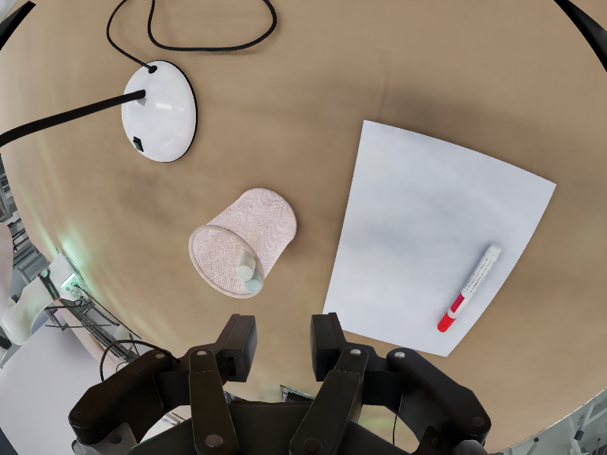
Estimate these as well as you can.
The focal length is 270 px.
**Question:** Between the white lamp at 159,134 and pixel 243,325, what's closest to the camera?
**Answer:** That would be pixel 243,325.

**Question:** closer to camera: the pale pink pen cup at 277,234 or pixel 299,374?
**Answer:** It looks like the pale pink pen cup at 277,234 is nearer.

**Question:** From this vantage point, how far off is pixel 507,1?
**Answer:** It's about 13.1 cm away.

**Question:** Find the depth of pixel 260,360.
**Answer:** 54.1 cm.

**Question:** Which one is deeper in the image, pixel 512,164 or pixel 141,42?
**Answer:** Pixel 141,42, by depth.

**Question:** Estimate the distance between the camera and pixel 273,132.
**Answer:** Depth: 27.6 cm.

